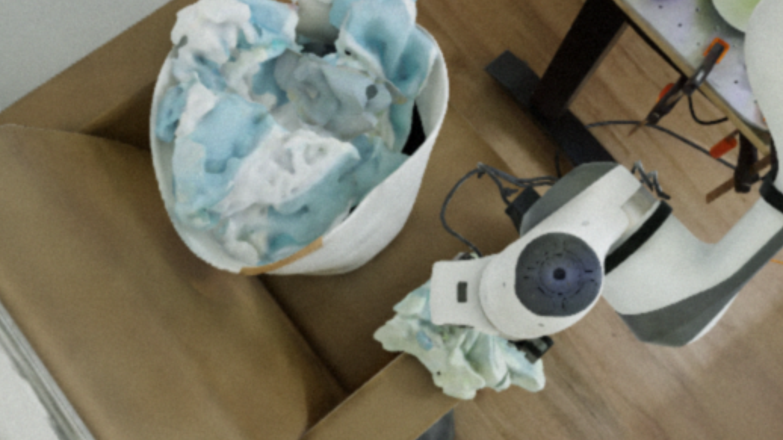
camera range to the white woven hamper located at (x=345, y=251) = 112.9 centimeters
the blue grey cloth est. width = 9.6 centimeters
